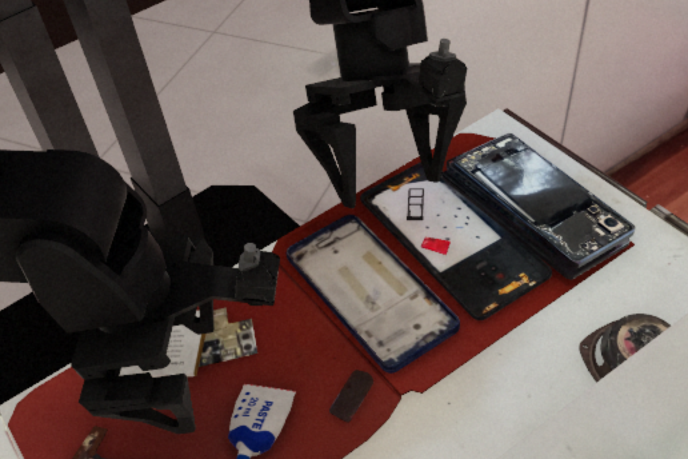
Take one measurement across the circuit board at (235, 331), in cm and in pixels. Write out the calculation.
Actual size ~ 4.0 cm
Endpoints: (205, 338), (253, 328)
Size in pixels = sqrt((253 - 205)**2 + (338 - 328)**2) = 49 px
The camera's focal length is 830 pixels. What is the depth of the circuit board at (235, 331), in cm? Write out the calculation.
Distance = focal length * actual size / size in pixels = 830 * 4.0 / 49 = 67.8 cm
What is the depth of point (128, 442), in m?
0.639
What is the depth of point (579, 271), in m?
0.694
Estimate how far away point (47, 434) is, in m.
0.651
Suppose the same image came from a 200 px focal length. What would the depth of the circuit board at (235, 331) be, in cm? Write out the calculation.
Distance = focal length * actual size / size in pixels = 200 * 4.0 / 49 = 16.3 cm
